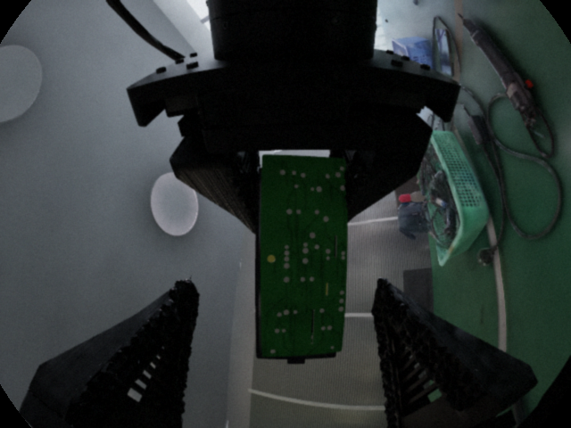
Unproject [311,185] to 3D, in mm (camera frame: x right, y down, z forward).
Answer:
(11, -11, 93)

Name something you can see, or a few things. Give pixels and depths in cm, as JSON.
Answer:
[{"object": "green circuit board", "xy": [302, 225], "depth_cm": 9.1}, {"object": "dark electric screwdriver", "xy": [511, 86], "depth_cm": 18.6}, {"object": "phone", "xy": [445, 38], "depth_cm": 37.5}]

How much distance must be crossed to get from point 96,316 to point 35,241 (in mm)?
686

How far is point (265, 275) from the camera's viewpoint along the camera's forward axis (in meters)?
0.09

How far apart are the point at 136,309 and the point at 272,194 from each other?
1981 millimetres

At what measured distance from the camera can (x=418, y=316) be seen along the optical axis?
0.202 ft

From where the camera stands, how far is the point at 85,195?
1.18 m

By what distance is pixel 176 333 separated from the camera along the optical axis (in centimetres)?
8.1

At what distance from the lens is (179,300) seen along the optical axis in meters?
0.08

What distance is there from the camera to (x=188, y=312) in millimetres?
89

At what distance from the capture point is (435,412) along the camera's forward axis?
0.04 m

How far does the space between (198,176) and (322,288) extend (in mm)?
64

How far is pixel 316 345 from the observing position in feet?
0.29

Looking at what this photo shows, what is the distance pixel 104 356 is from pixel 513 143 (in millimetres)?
553

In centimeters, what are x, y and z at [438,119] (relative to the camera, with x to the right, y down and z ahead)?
(58.1, -35.7, 68.4)

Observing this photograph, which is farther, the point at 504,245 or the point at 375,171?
the point at 504,245

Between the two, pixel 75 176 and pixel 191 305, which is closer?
pixel 191 305

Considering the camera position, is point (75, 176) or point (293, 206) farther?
point (75, 176)
